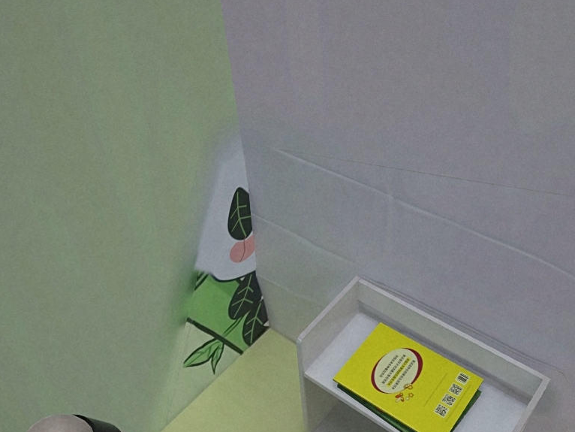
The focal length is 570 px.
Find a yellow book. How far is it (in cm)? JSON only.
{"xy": [395, 380], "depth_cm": 104.3}
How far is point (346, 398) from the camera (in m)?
1.056
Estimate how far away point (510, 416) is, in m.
1.021
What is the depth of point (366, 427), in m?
1.315
